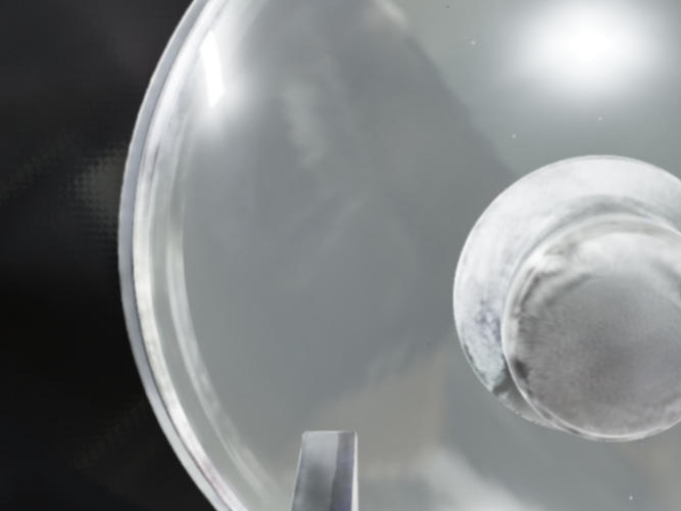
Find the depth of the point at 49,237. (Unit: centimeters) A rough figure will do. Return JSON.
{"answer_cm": 34}
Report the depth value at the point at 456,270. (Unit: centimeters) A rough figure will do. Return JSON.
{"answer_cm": 23}
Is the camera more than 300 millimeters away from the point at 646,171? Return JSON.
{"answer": false}
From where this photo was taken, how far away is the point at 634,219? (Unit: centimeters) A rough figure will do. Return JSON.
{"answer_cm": 20}
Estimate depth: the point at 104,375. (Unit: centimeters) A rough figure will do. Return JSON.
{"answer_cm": 35}
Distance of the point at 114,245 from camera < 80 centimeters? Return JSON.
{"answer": true}
